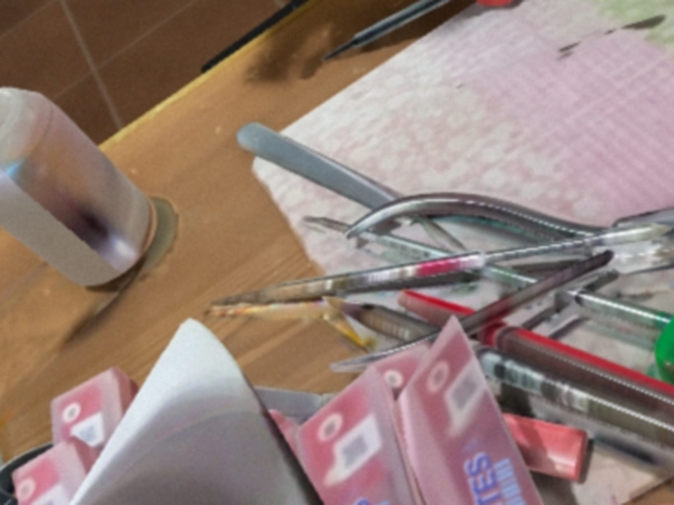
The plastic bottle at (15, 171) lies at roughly 11.7 inches from the camera.
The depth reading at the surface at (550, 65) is 13.0 inches.
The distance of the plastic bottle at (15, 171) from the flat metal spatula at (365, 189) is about 5.2 inches.
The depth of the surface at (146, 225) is 14.0 inches.
